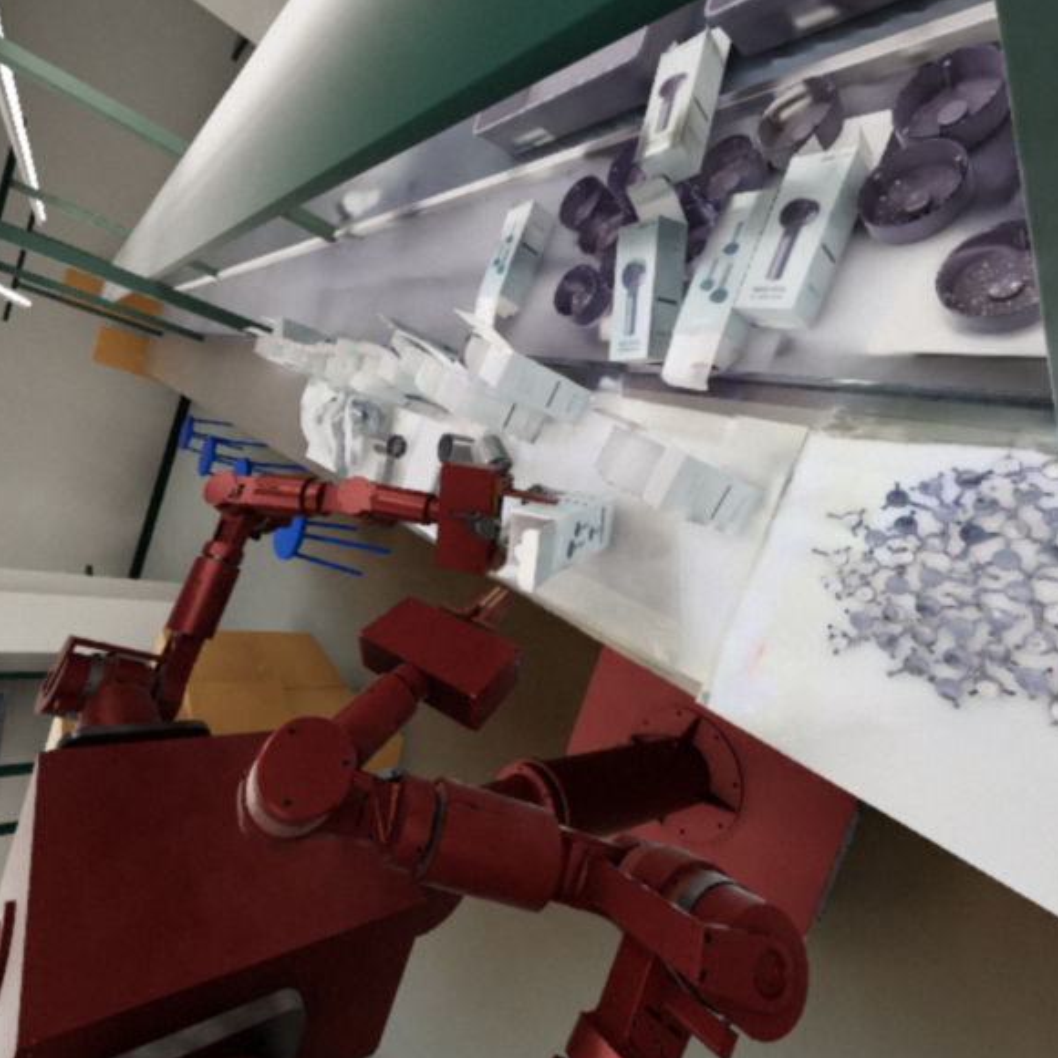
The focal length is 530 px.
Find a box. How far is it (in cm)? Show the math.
Position in the image: (681, 79)
Endpoints: (651, 94), (714, 109)
Apparent size = sqrt((714 - 651)^2 + (109 - 94)^2) = 65 px
Actual size: about 9.1 cm
Depth = focal length * actual size / apparent size = 530 * 9.1 / 65 = 74.2 cm
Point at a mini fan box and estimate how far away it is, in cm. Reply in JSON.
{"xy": [460, 391], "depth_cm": 79.0}
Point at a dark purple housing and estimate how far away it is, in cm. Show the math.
Position in the image: (902, 203)
Endpoints: (897, 151), (938, 233)
Apparent size = sqrt((938 - 897)^2 + (233 - 151)^2) = 92 px
Actual size: about 9.8 cm
Depth = focal length * actual size / apparent size = 530 * 9.8 / 92 = 56.5 cm
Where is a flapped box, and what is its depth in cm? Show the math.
Position in the image: (705, 301)
Endpoints: (690, 388), (765, 189)
Apparent size = sqrt((765 - 690)^2 + (388 - 189)^2) = 213 px
Actual size: about 24.7 cm
Depth = focal length * actual size / apparent size = 530 * 24.7 / 213 = 61.5 cm
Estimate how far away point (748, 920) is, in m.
0.313
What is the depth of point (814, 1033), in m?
1.055
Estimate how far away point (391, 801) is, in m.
0.375
